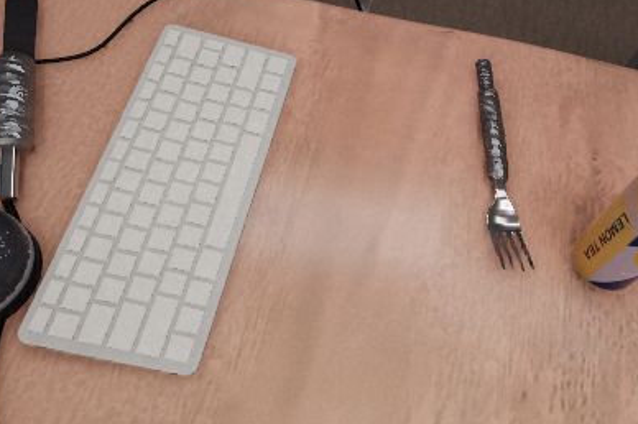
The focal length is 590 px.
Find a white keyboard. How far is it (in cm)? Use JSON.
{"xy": [216, 89], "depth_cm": 47.5}
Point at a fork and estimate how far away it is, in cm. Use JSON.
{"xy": [507, 222], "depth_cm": 46.2}
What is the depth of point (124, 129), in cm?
44.4
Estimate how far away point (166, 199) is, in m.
0.426
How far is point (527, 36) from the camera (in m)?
1.593
